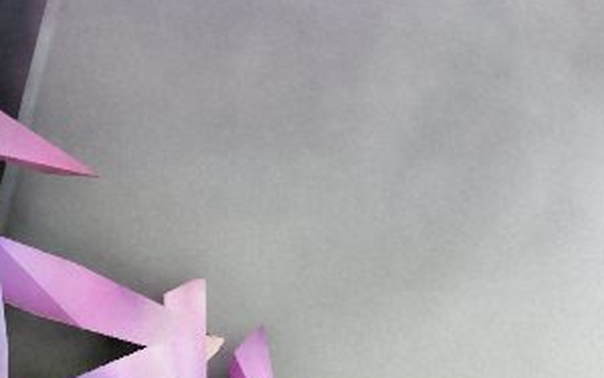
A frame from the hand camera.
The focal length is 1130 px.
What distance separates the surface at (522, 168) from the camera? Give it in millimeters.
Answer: 79 mm
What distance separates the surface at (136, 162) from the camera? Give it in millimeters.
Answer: 47 mm
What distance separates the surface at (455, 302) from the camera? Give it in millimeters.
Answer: 76 mm
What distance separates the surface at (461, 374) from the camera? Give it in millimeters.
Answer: 80 mm
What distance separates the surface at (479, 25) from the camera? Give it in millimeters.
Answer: 68 mm
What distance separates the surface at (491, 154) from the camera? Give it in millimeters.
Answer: 74 mm
